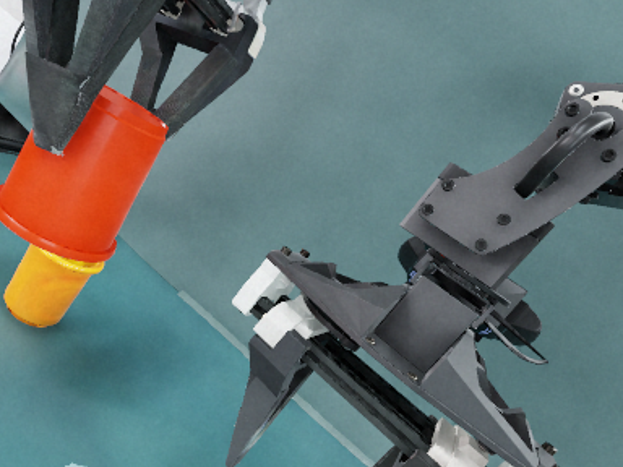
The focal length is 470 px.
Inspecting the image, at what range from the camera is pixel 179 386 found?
0.393m

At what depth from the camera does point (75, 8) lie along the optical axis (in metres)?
0.167

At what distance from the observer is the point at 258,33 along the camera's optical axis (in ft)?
0.797

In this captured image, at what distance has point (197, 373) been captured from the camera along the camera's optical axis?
1.415ft

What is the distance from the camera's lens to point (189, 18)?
0.761 feet

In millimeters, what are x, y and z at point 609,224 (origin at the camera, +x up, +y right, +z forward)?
(5, 273, 542)

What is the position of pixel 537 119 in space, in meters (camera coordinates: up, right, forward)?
(0.112, 0.213, 0.552)

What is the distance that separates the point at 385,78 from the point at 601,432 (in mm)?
425

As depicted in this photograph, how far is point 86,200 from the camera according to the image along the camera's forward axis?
18.6 cm

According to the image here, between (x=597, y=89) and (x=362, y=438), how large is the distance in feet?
1.441

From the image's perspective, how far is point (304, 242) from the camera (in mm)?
587

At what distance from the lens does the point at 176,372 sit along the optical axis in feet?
1.338
